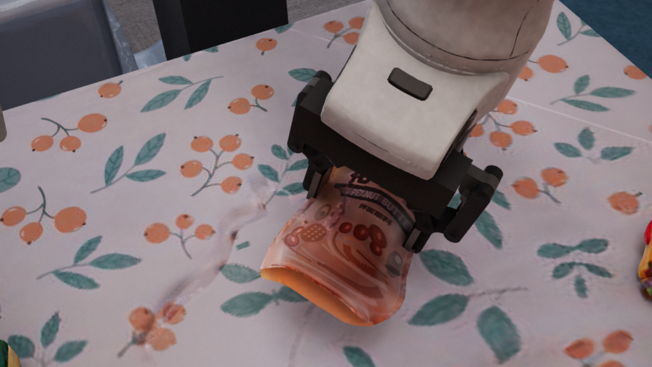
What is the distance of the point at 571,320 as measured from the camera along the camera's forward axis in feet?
1.860

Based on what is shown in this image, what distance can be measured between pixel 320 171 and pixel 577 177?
0.861 ft

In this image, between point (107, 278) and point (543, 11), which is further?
point (107, 278)

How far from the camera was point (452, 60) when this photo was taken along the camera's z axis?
1.209 ft

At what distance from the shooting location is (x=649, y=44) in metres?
0.790

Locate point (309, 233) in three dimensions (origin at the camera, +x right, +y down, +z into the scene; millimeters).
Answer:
(-12, 35, 529)

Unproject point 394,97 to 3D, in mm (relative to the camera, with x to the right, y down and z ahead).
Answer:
(33, -41, 366)

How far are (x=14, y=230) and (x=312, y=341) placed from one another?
280 mm

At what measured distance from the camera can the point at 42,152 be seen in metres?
0.714

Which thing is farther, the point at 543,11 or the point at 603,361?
the point at 603,361

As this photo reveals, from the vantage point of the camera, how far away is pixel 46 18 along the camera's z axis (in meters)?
0.906

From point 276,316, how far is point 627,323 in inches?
10.24

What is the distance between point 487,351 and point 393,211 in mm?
121

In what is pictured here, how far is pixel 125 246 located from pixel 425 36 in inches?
14.30

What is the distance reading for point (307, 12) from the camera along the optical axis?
84.83 inches

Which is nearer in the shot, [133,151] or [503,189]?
[503,189]

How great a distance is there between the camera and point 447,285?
1.945ft

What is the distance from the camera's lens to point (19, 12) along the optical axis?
2.915ft

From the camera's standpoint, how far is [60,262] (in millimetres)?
624

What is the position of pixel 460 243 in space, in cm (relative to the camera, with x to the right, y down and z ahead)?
(10.9, 4.9, 62.1)

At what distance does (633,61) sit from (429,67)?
0.481 m

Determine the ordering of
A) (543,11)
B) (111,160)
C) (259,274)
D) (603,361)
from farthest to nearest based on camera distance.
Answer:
(111,160)
(259,274)
(603,361)
(543,11)

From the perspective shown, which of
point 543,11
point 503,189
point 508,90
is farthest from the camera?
point 503,189
